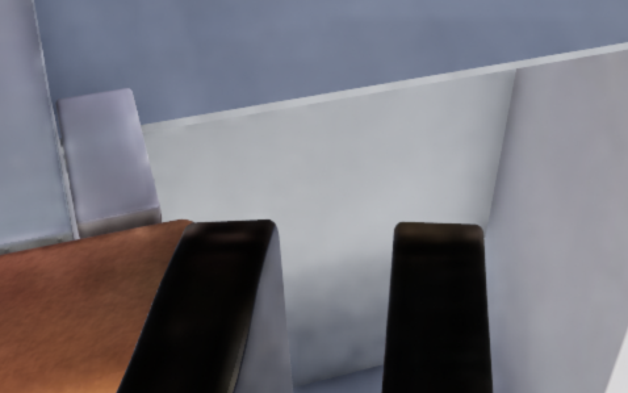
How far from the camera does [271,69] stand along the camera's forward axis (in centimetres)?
32.0

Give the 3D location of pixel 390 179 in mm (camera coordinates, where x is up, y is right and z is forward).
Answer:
(8, 38, 534)

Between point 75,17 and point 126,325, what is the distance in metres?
0.138

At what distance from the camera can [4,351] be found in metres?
0.222

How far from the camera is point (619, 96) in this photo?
407 millimetres

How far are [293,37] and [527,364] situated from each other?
29.6 cm

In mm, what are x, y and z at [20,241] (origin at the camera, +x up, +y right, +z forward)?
(-9, -62, 242)

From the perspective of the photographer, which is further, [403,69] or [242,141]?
[242,141]

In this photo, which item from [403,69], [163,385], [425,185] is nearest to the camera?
[163,385]

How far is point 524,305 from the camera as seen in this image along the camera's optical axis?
1.809 feet

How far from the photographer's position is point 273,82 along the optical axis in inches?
12.43

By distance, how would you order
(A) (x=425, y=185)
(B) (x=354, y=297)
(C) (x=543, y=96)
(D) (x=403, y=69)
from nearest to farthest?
(D) (x=403, y=69), (C) (x=543, y=96), (A) (x=425, y=185), (B) (x=354, y=297)

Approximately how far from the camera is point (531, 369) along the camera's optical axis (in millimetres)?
561

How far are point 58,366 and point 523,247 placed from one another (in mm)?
352

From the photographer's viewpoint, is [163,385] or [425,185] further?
[425,185]

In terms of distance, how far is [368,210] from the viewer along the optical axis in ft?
1.793

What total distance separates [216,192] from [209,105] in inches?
7.90

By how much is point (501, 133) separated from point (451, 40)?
20.8cm

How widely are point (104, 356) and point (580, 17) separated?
0.632 feet

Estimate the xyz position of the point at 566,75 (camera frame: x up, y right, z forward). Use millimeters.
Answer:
(51, 106, 449)

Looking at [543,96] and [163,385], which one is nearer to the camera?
[163,385]

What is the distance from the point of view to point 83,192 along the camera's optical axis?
251 millimetres

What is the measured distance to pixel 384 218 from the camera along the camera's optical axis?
55.5 centimetres
